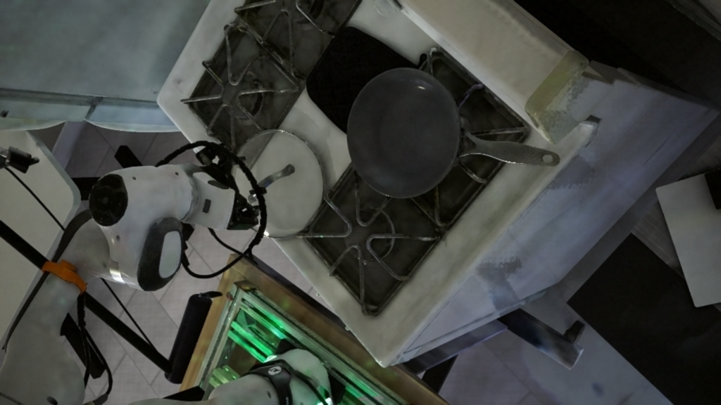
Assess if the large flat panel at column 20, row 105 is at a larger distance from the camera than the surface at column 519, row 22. yes
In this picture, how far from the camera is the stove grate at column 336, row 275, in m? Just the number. 1.4
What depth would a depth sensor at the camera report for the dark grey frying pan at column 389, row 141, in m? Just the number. 1.2
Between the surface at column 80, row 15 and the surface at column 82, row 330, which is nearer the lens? surface at column 82, row 330
